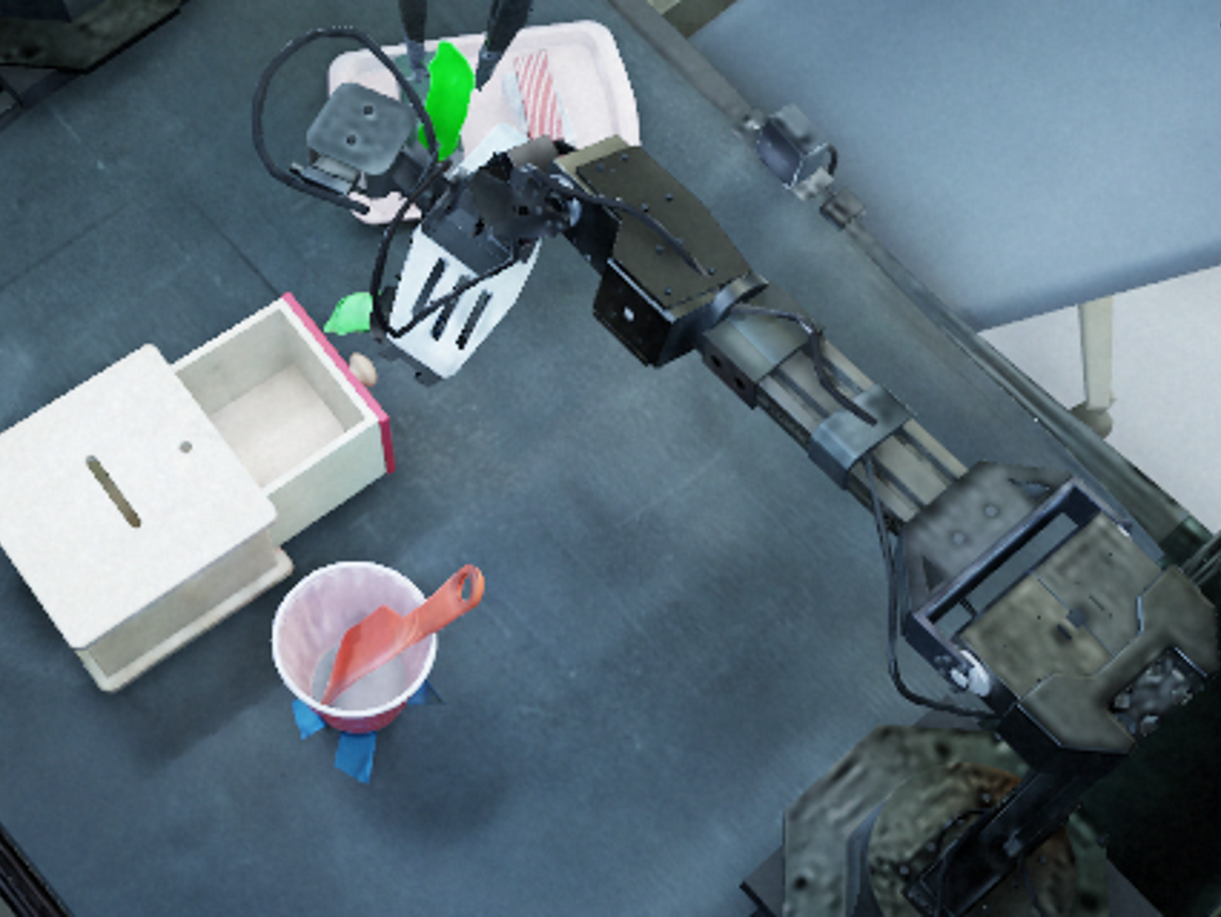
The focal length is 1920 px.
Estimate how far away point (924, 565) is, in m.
0.834
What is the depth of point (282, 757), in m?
1.255
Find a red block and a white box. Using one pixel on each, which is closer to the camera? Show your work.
Red block: pixel (537, 78), depth ≈ 142.2 cm
White box: pixel (179, 522), depth ≈ 119.8 cm
Depths: 119.8 < 142.2
Answer: white box
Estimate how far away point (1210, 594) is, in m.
1.330
